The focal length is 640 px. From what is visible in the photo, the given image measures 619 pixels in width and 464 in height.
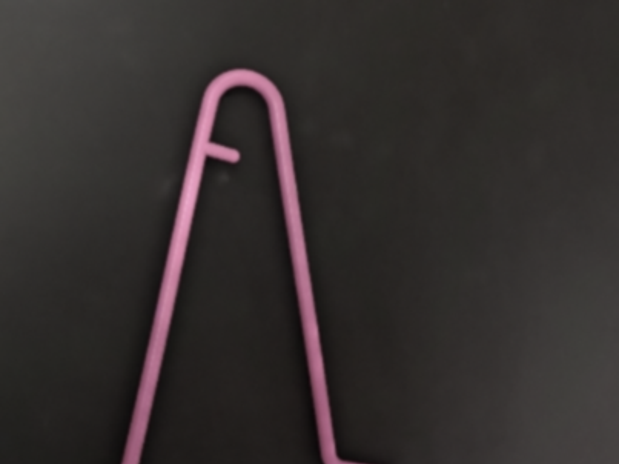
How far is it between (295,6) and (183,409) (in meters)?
0.190

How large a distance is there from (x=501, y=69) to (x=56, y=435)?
276 mm

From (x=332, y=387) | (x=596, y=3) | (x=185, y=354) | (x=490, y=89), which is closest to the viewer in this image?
(x=185, y=354)

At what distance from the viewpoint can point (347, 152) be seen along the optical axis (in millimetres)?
308

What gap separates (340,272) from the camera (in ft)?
1.010

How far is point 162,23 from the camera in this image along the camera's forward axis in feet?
0.911

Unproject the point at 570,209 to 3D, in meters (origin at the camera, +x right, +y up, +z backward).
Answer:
(0.145, 0.012, -0.355)

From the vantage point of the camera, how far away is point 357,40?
1.014ft

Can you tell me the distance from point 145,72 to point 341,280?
0.129m

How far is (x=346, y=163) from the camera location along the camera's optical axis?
1.011 ft

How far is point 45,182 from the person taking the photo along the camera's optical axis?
0.263 metres

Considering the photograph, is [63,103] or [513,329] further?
[513,329]

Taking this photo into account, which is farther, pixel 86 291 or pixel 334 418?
pixel 334 418

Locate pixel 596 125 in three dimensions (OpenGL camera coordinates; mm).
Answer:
(161, 60, -360)

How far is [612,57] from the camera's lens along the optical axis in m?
0.363

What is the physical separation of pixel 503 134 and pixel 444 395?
0.140m

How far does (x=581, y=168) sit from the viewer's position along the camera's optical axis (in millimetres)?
357

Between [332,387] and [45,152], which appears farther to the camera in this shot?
[332,387]

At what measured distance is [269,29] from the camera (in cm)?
29.4

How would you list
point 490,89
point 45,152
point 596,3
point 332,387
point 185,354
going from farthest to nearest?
point 596,3, point 490,89, point 332,387, point 185,354, point 45,152

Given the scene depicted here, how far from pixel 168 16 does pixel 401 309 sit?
0.573 feet

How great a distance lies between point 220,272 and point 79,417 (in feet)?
0.276

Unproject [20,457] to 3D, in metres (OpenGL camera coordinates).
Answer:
(-0.118, -0.092, -0.261)
